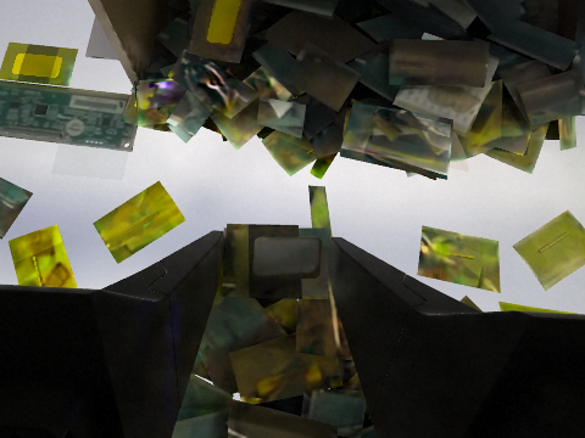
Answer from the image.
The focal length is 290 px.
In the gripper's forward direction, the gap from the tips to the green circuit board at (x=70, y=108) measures 8 centimeters.
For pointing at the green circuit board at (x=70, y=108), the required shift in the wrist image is up.
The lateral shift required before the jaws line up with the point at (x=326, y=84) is 3 centimeters to the right.
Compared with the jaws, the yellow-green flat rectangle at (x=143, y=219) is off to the left.
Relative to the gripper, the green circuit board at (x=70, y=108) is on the left.
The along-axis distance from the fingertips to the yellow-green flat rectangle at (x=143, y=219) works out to 4 centimeters.
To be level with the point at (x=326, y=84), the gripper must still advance 6 centimeters.
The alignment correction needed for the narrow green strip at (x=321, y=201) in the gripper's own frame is 3 centimeters to the right and 0 centimeters up.
